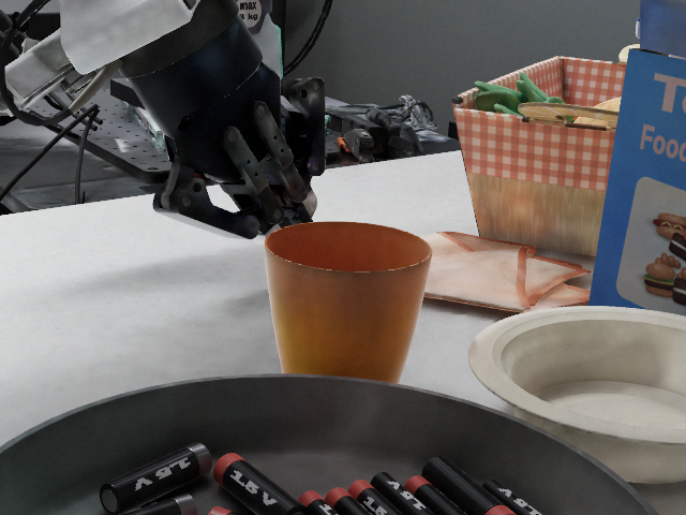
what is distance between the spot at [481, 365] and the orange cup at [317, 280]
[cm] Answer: Roughly 8.4 cm
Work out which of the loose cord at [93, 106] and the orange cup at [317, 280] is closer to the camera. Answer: The orange cup
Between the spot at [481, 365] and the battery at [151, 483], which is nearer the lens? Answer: The battery at [151, 483]
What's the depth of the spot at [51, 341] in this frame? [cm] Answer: Roughly 61.2 cm
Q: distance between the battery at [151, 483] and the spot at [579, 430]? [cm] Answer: Roughly 17.1 cm
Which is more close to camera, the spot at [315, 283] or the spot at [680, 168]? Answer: The spot at [315, 283]
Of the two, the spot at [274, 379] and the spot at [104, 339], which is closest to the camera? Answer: The spot at [274, 379]
